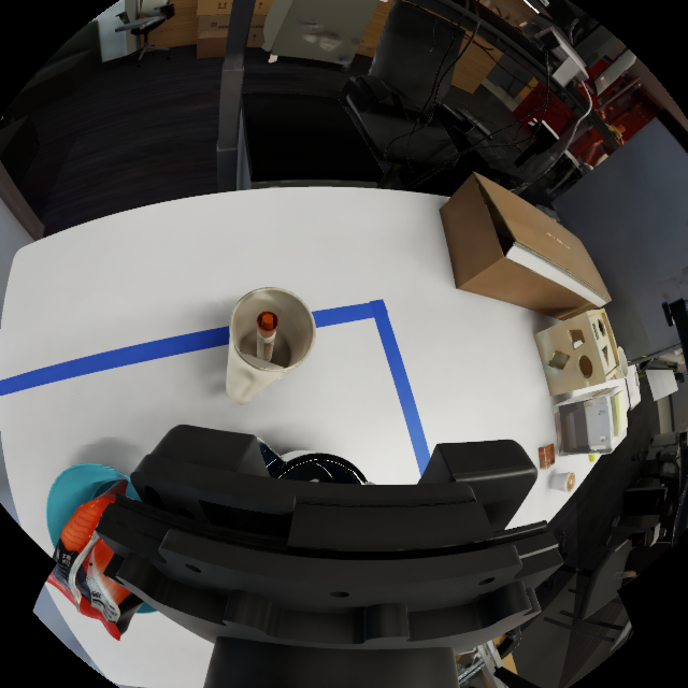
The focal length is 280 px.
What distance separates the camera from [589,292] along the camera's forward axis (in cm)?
42.9

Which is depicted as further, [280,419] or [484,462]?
[280,419]

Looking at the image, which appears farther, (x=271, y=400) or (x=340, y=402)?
(x=340, y=402)

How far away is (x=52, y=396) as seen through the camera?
0.739ft

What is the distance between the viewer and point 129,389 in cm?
27.1

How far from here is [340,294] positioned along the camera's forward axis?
39.6 cm

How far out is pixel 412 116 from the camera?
1.00m

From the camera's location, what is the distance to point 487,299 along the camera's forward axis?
496mm

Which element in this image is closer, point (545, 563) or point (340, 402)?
point (545, 563)

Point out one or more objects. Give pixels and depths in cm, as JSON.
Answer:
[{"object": "beige cup", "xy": [285, 305], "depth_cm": 28.1}, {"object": "cardboard box", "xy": [482, 225], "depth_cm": 40.6}, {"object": "white plastic container", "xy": [567, 413], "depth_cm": 45.5}, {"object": "wooden shape sorter box", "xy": [589, 367], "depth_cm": 48.5}]

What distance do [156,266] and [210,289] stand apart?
0.306 ft

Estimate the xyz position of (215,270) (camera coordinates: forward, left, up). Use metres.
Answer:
(0.349, 0.175, 0.100)

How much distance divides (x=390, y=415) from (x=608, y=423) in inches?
16.75

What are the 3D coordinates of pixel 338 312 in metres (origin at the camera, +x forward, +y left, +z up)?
(0.387, 0.008, 0.044)

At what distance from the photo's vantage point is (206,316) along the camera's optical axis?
12.93 inches

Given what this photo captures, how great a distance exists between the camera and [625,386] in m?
0.68

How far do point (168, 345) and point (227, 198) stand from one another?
252mm

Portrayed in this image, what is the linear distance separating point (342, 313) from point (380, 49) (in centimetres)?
126.1
